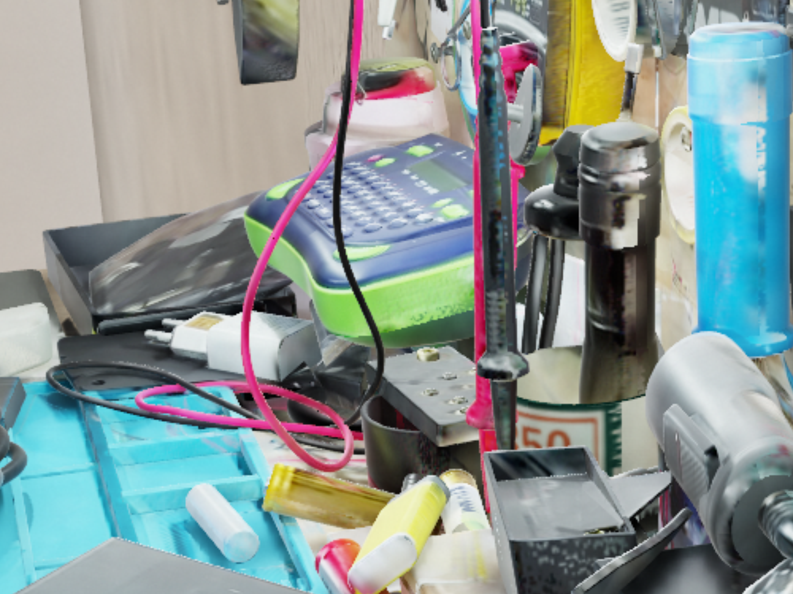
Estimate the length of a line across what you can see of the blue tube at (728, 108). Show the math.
Physical size ≈ 3.0 cm
Endpoints: (688, 109), (792, 107)
Apparent size = sqrt((792 - 688)^2 + (109 - 107)^2) = 104 px
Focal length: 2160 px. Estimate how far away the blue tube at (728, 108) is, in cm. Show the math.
Distance = focal length * physical size / apparent size = 2160 * 3.0 / 104 = 62.3 cm
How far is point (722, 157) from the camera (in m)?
0.638
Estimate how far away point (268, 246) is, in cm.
75.0
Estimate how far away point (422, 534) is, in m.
0.678
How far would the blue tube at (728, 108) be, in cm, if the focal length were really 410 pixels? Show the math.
Distance = focal length * physical size / apparent size = 410 * 3.0 / 104 = 11.8 cm
